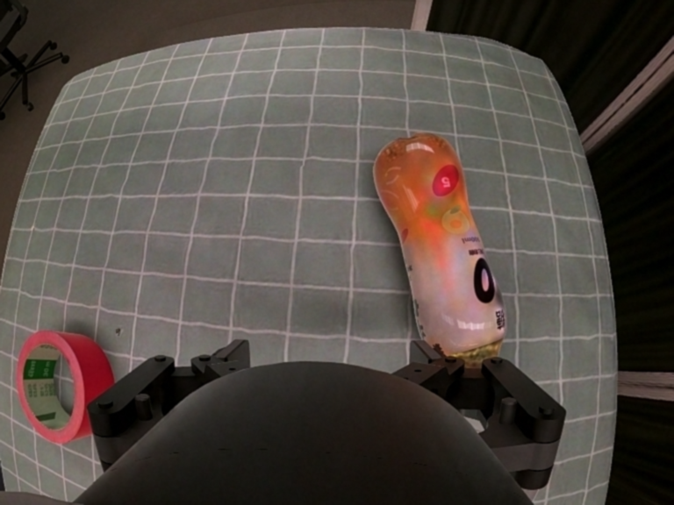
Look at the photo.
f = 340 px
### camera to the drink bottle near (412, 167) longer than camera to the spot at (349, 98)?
nope

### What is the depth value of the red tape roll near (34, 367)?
22.5 centimetres

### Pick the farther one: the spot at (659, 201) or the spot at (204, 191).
the spot at (659, 201)

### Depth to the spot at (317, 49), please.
34.2 centimetres

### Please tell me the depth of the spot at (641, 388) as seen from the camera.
40.7 centimetres

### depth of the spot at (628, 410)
44.5 centimetres

